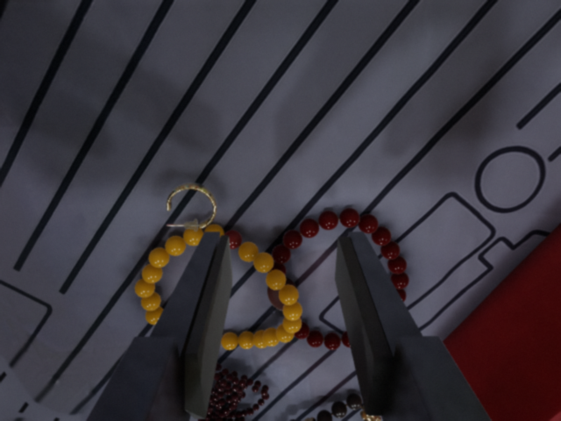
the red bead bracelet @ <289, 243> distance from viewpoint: 13.8 cm
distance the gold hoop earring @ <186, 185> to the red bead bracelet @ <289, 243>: 4.4 cm
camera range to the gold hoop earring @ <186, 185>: 12.7 cm
